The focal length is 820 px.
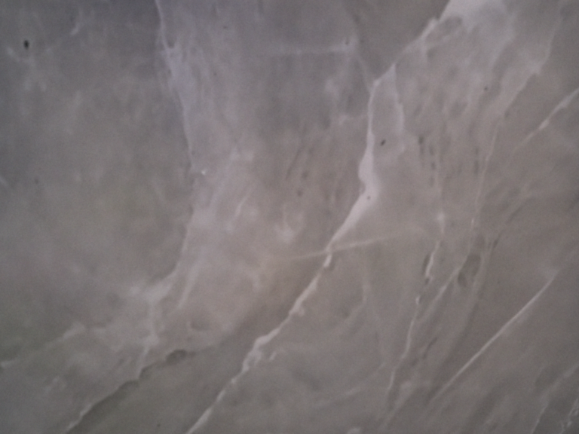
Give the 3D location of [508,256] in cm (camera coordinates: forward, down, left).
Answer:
(27.1, 1.3, -7.3)

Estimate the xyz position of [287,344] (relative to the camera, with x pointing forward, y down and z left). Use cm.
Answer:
(28.0, 4.4, 0.1)

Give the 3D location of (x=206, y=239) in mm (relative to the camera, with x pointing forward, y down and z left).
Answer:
(255, 7, 26)

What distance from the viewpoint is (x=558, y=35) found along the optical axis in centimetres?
23.3

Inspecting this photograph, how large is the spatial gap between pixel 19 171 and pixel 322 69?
9.2 centimetres

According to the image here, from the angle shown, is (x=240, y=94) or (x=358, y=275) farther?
(x=358, y=275)

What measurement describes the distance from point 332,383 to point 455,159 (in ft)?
0.312

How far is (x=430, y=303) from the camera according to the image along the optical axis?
278 mm

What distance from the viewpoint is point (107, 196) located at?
243 mm

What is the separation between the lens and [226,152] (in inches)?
9.46

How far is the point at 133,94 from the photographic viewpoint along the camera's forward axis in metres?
0.228

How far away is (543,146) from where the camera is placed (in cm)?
25.1

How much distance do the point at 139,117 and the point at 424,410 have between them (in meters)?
0.154

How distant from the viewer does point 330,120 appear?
239mm

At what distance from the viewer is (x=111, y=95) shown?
0.228 meters

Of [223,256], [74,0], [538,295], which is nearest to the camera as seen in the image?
[74,0]

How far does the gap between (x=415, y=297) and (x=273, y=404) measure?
6.5 centimetres

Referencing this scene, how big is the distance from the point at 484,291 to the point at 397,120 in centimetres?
7.4

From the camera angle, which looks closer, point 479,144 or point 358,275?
point 479,144

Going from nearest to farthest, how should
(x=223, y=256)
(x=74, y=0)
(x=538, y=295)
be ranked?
(x=74, y=0) < (x=223, y=256) < (x=538, y=295)

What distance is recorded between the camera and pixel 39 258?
252 millimetres

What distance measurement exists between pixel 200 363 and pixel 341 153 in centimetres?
9.1

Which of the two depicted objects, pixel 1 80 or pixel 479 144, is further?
pixel 479 144
